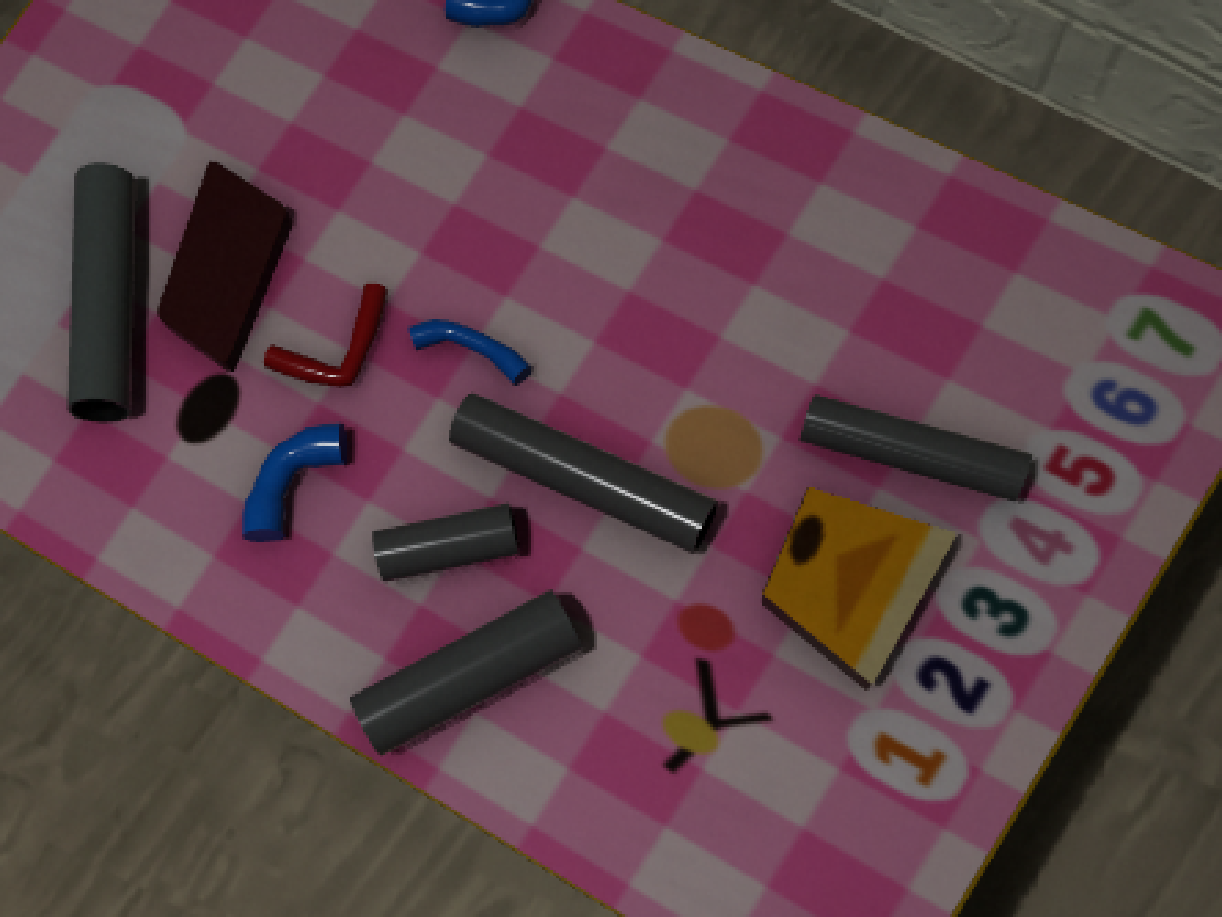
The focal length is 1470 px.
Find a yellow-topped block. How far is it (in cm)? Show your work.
Position in the image: (835, 568)
Endpoints: (809, 642), (883, 509)
Size in pixels = √((883 - 809)² + (642 - 509)²) = 152 px
Physical size ≈ 6.7 cm
Depth = focal length · physical size / size in pixels = 1470 · 6.7 / 152 = 64.8 cm
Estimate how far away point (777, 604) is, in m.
0.639
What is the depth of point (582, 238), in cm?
71.1
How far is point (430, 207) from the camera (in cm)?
72.7
